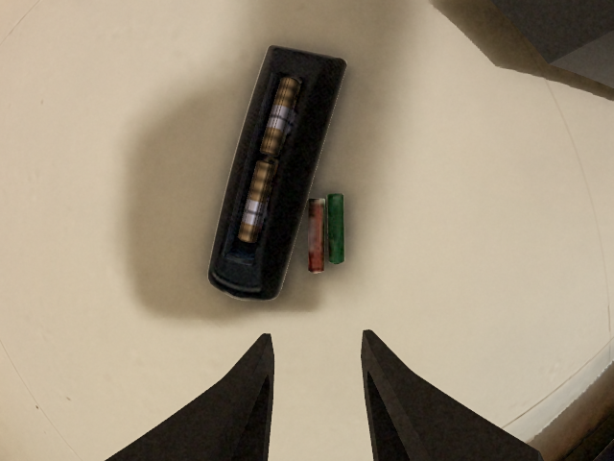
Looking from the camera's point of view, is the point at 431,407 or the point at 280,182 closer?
the point at 431,407

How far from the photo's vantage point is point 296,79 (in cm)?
17.1

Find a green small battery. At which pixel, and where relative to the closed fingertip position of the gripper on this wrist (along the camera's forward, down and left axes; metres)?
(335,224), offset (0.075, -0.045, -0.013)

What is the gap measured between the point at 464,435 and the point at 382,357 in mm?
38

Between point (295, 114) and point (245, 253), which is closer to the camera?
point (295, 114)

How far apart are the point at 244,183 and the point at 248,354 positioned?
0.391ft

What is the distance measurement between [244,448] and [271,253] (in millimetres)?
113

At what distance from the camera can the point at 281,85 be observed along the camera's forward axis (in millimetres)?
167

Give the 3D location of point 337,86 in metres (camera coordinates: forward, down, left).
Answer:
(0.171, -0.086, -0.018)

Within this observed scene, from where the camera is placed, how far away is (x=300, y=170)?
0.562 ft

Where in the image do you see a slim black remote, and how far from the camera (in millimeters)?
[277, 114], 168 millimeters

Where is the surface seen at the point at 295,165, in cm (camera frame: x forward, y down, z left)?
(17.0, -3.6, 0.6)

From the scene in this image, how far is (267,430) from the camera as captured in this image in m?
0.085

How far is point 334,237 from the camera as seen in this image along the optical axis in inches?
7.21

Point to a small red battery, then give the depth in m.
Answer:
(314, 253), 0.184 m

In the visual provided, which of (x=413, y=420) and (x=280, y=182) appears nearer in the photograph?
(x=413, y=420)

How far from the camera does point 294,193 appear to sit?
173mm

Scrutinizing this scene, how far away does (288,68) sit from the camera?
0.538 ft

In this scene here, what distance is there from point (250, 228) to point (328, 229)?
0.046m

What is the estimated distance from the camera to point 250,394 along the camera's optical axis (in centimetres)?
7.1
